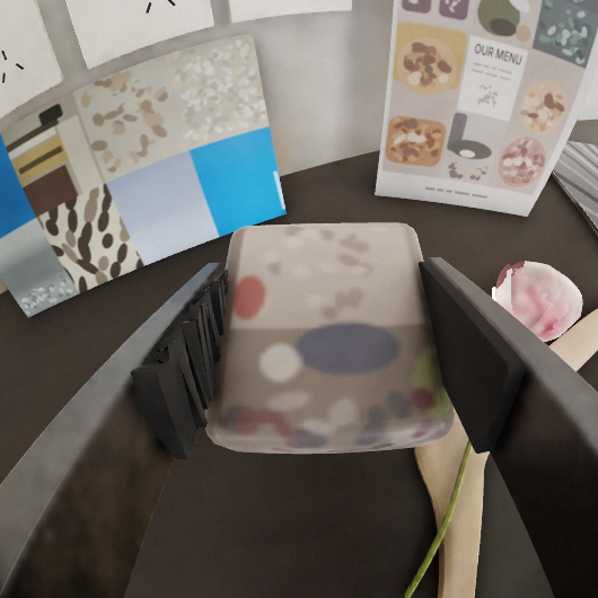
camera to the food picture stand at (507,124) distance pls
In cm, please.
~17.1 cm
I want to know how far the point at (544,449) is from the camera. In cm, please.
~3.1 cm
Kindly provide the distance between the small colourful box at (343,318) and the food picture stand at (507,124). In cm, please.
~20.7 cm
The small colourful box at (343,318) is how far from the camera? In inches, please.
~2.9 in
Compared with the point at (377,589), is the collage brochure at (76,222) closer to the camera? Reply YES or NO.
NO
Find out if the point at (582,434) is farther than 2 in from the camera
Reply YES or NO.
NO
